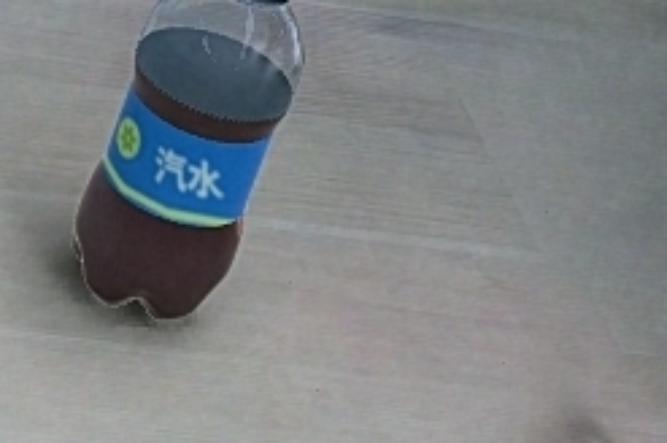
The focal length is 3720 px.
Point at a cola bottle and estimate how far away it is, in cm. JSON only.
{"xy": [214, 112], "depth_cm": 134.5}
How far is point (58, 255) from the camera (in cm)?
143.2
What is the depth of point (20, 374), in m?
1.36
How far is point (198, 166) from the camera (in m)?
1.36
